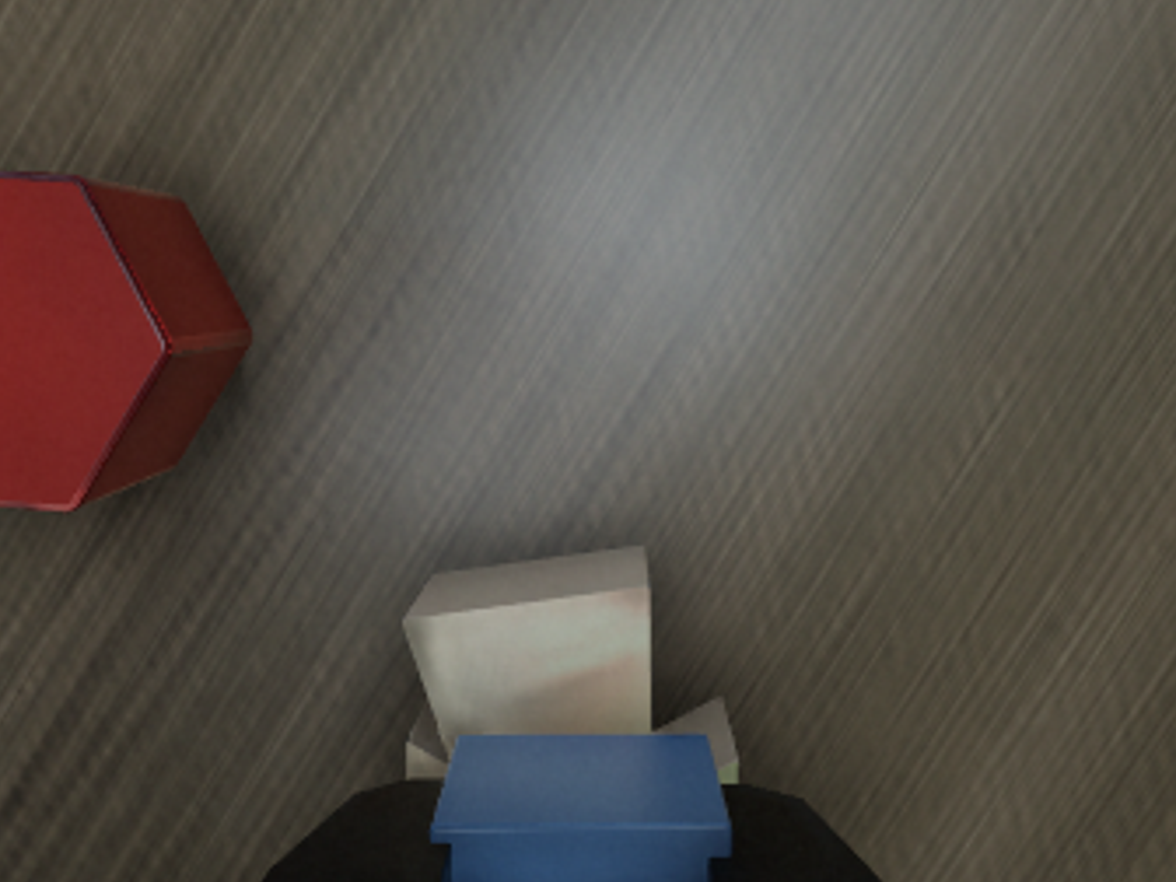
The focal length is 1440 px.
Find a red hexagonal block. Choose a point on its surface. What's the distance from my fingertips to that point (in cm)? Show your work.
Where the fingertips would meet: at (582, 871), depth ≈ 16.8 cm
Red hexagonal block: at (19, 320), depth ≈ 16.9 cm
Ahead = object depth − fingertip depth = 16.9 − 16.8 = 0.1 cm
Right of the fingertips ≈ -6.6 cm
Down from the fingertips ≈ -6.4 cm
Straight-line distance = √(ahead² + right² + down²) = √(0.1² + (-6.6)² + (-6.4)²) = 9.2 cm
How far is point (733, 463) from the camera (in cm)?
21.1
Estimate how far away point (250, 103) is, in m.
0.208
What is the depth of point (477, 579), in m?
0.202
